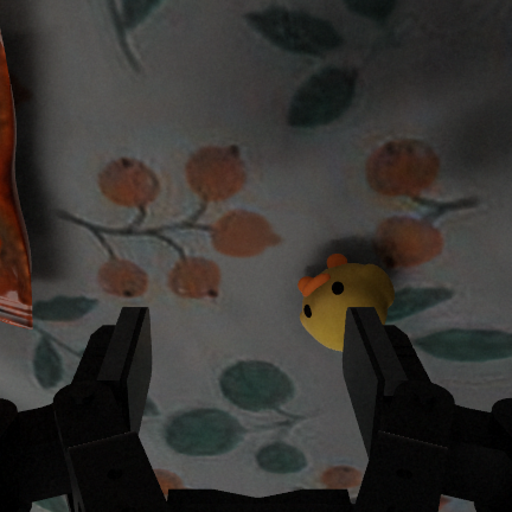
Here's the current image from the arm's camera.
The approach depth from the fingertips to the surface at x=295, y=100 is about 6.2 cm.
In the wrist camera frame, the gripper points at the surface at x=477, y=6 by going up.
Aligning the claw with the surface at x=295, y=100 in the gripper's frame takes 1.7 cm right and 5.4 cm up.
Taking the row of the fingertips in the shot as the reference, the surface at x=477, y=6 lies above it.
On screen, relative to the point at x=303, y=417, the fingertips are higher.
